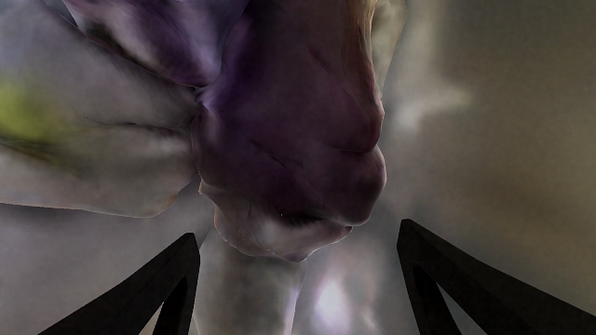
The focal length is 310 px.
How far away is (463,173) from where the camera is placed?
114 millimetres

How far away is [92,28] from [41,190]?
0.170 ft

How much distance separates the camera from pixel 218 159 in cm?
10.0

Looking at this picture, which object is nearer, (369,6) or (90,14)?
(90,14)

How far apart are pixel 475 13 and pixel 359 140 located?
0.056 metres

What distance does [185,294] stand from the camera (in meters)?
0.100

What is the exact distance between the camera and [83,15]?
72 millimetres

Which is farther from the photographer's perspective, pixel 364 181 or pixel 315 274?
pixel 315 274

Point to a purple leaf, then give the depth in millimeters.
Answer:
[299,160], 102 millimeters

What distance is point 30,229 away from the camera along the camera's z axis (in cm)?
11.1

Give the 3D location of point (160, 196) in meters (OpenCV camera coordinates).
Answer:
(-0.048, 0.010, 0.108)

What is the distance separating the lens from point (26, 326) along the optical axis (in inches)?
4.88

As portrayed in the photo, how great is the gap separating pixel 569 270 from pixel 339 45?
9.2 cm

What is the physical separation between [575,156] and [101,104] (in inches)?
5.47

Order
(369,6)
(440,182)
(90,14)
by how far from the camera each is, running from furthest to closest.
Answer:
(440,182) → (369,6) → (90,14)

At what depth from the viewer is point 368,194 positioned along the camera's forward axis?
108 millimetres

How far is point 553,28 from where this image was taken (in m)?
0.088

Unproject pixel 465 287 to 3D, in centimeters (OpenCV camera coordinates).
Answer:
(3.8, 2.8, 7.1)
